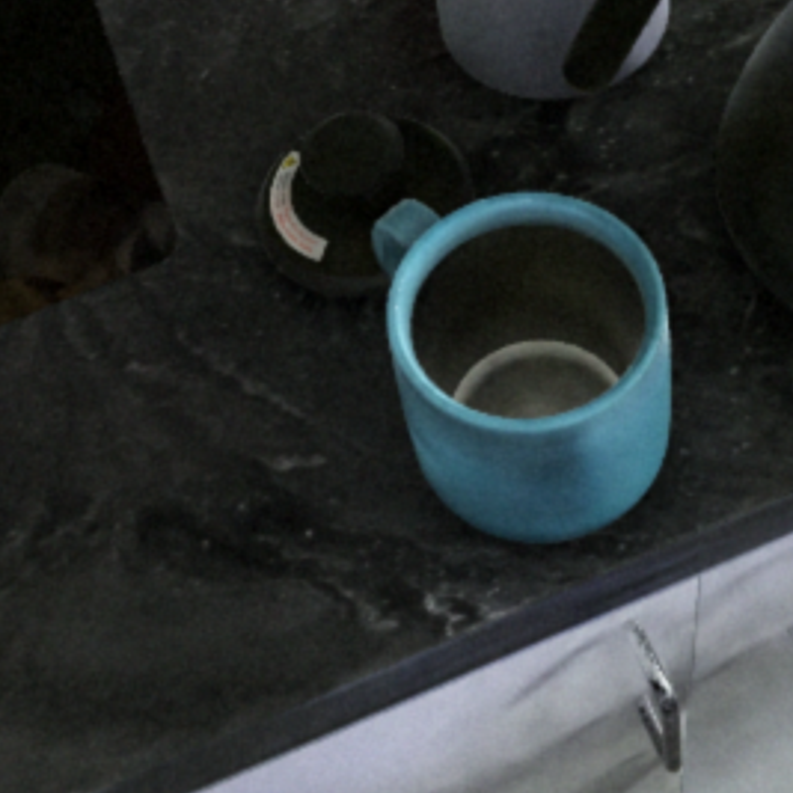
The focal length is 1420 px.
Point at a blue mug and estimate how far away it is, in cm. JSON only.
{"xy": [503, 423], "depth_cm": 39.0}
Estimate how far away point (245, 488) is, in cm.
48.4
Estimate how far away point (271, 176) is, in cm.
54.1
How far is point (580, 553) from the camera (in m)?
0.455
